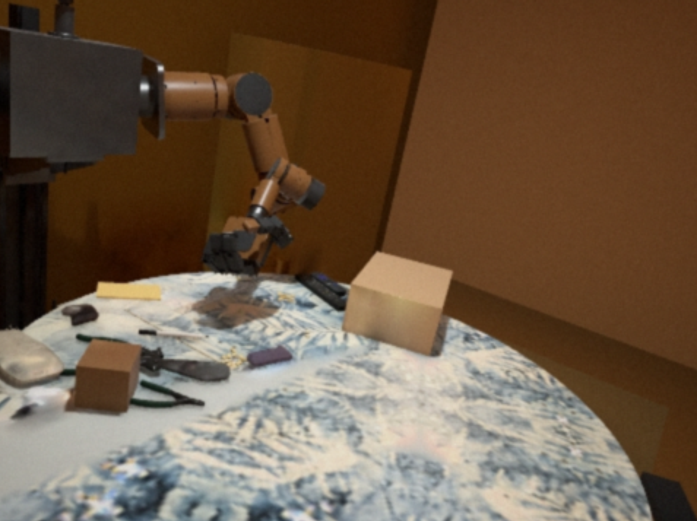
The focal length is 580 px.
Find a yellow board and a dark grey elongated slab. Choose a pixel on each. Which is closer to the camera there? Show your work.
Yellow board: at (138, 291), depth ≈ 139.0 cm
Dark grey elongated slab: at (184, 367), depth ≈ 108.5 cm
Depths: 108.5 < 139.0
Answer: dark grey elongated slab
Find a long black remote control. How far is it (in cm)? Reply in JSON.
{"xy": [336, 304], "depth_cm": 149.7}
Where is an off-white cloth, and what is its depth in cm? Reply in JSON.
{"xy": [25, 365], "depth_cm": 97.9}
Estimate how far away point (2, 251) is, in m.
1.587
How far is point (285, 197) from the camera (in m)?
1.516
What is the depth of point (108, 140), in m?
1.458
